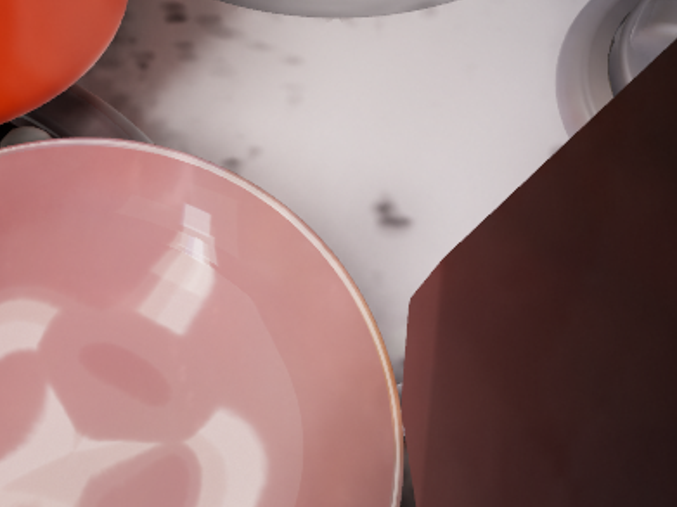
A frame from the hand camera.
Prompt: depth check: the spot at pixel (120, 494) vs the spot at pixel (431, 378), which is farther
Response: the spot at pixel (120, 494)

Prompt: What is the depth value of the spot at pixel (70, 440)? Report lengths in mm. Say it as you would aloud.
Response: one hundred eighty-four millimetres

Prompt: Which one is farther, camera-wise: the spot at pixel (525, 462) or the spot at pixel (37, 130)?
Response: the spot at pixel (37, 130)

